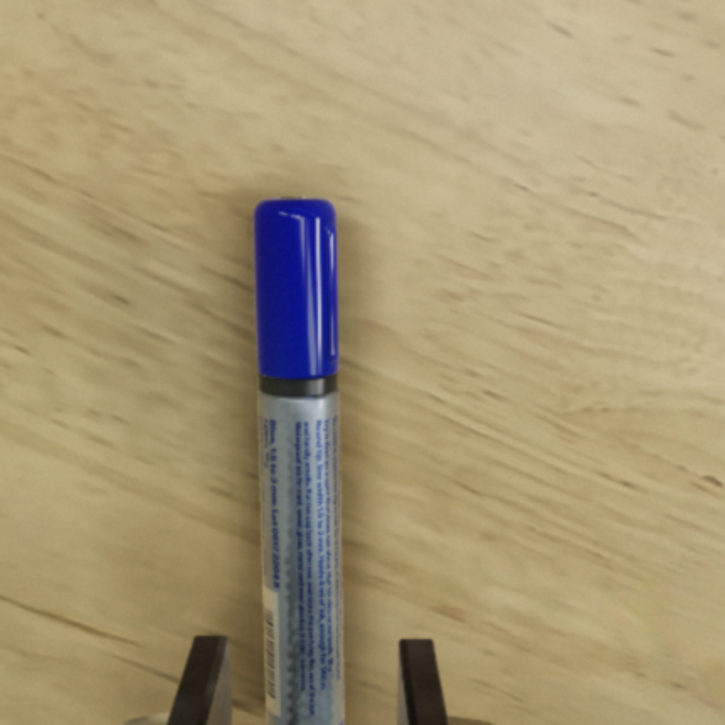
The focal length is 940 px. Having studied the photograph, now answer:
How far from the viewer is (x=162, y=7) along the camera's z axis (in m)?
0.199

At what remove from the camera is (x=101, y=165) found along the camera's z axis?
0.672 feet

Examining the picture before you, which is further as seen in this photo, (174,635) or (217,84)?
(174,635)

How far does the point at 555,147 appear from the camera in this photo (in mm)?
206

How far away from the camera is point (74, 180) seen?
0.205 meters

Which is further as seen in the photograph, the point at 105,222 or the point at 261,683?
the point at 261,683

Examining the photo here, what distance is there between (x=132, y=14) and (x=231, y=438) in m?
0.091

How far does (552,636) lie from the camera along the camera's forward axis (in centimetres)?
22.7

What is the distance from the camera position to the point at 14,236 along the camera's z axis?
0.680ft

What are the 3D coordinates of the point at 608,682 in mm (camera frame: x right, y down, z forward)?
(61, 80, 230)

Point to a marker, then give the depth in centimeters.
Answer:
(305, 638), 20.6 centimeters

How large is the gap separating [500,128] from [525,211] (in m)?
0.018

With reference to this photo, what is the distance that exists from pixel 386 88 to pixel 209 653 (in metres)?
0.120

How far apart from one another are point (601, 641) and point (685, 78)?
12.9 cm

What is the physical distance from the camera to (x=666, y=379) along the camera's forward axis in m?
0.216

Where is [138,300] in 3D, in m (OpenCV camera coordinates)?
(-0.050, -0.013, 0.210)

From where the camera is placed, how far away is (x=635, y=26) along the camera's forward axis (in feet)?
0.662
